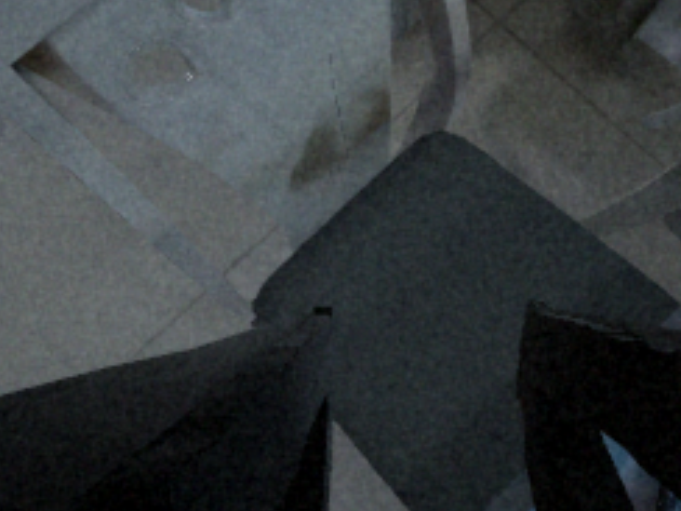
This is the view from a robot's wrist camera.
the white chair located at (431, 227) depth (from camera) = 75.7 cm
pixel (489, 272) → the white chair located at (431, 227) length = 8.9 cm
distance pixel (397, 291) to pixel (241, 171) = 25.6 cm
